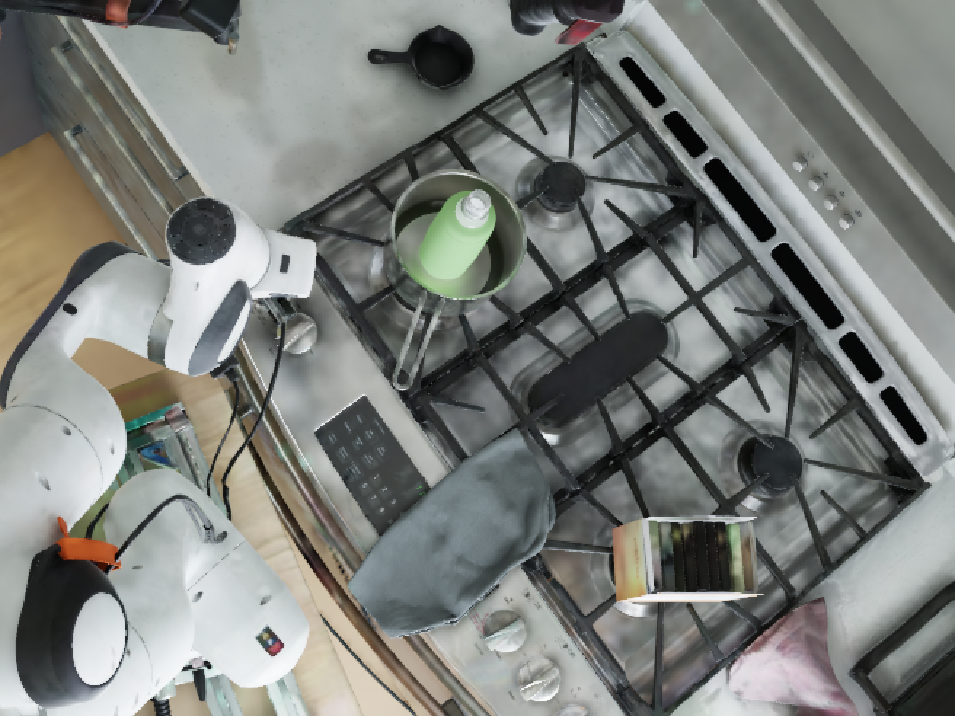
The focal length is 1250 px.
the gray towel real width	14 centimeters.
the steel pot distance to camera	160 centimeters.
